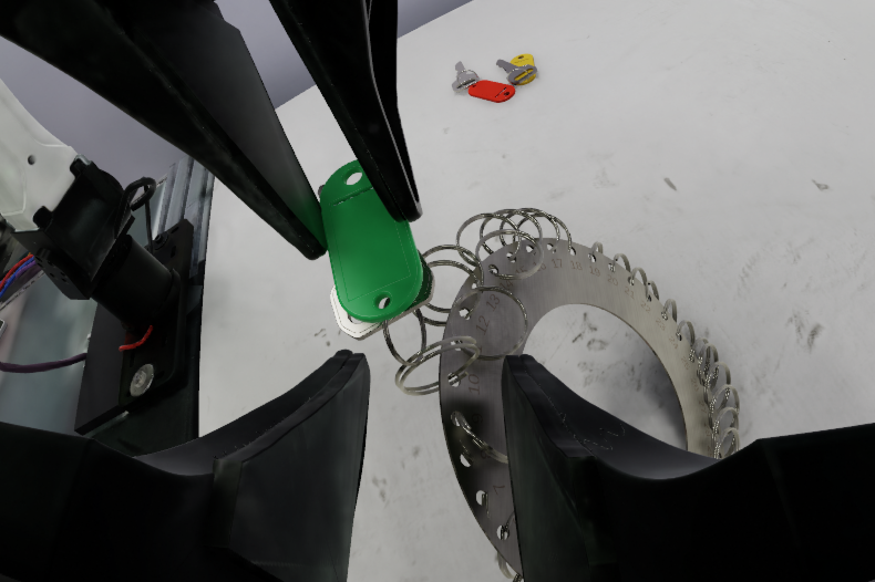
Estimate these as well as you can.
> how far do the fingers have to go forward to get to the grey round keyring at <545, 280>
I need it in meters. Return JSON.
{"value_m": 0.05}
> Determine the axial distance between the fingertips and the point at <110, 281>. I need it in meters. Return JSON.
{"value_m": 0.17}
> You're trying to reach the point at <110, 281>. Move left or right? Return JSON.
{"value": "left"}
